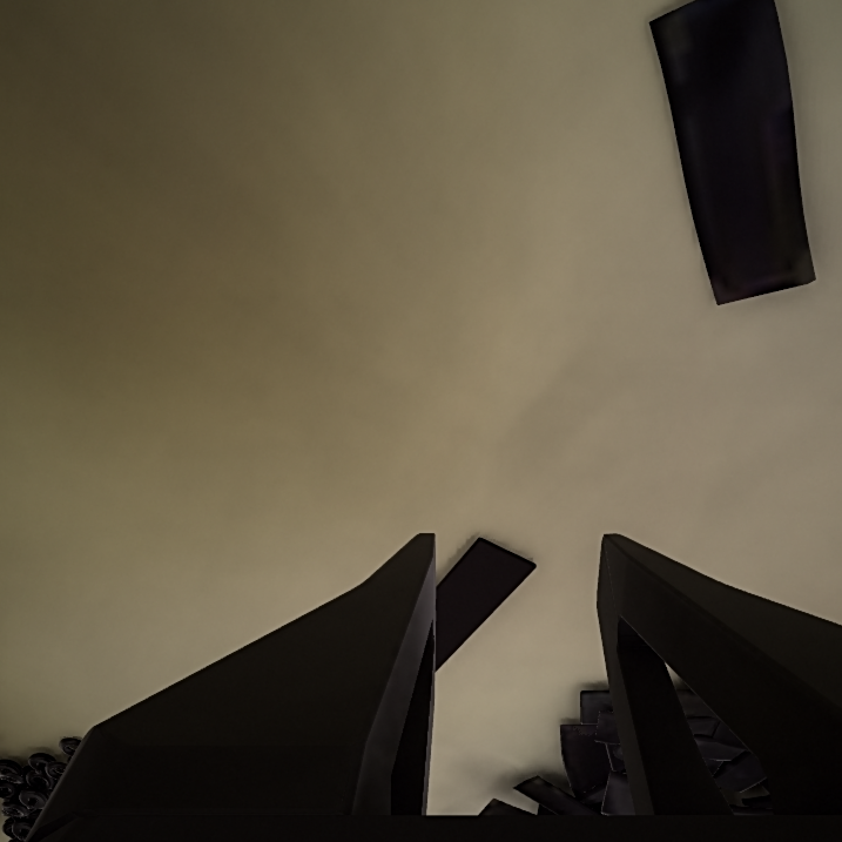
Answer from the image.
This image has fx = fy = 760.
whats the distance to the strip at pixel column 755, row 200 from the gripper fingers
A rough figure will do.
7 cm
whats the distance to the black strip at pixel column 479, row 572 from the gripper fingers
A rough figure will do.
5 cm
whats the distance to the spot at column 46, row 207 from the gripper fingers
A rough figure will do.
10 cm
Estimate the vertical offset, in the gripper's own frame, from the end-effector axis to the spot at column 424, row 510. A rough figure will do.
1 cm down
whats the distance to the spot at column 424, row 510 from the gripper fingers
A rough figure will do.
4 cm
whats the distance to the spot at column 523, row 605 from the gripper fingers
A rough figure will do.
6 cm
